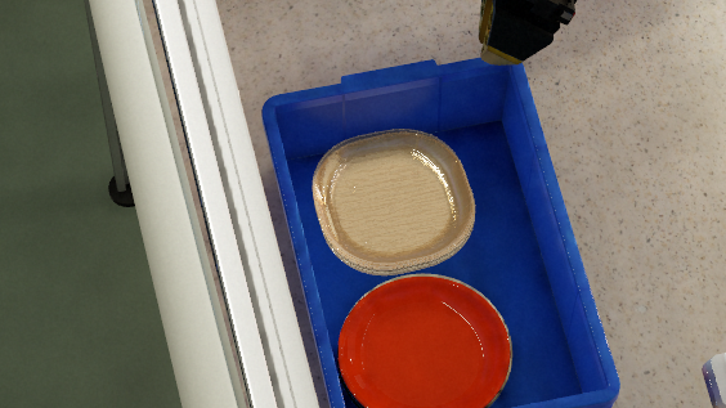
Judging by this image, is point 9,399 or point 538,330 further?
point 9,399

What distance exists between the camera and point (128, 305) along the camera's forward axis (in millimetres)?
3054

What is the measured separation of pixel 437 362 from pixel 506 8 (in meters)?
0.316

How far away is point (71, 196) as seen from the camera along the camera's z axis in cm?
313.6

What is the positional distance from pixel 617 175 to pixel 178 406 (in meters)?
0.901

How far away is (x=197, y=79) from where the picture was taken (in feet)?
3.985

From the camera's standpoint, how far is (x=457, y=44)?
2.338 metres

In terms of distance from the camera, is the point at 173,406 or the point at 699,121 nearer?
the point at 699,121

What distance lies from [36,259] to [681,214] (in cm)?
110.9

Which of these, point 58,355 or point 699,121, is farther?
point 58,355

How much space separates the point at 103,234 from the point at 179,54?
1.913m

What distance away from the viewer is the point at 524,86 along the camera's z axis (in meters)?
2.194

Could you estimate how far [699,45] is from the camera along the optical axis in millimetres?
2337

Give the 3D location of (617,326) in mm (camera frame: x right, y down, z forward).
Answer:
(229, 110, 2182)

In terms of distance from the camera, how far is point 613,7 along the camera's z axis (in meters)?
2.360

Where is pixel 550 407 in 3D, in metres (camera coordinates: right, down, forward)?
(0.157, 0.171, 2.031)

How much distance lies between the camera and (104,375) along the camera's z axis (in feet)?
9.855

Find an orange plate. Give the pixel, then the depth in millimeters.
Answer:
(449,363), 2127 millimeters
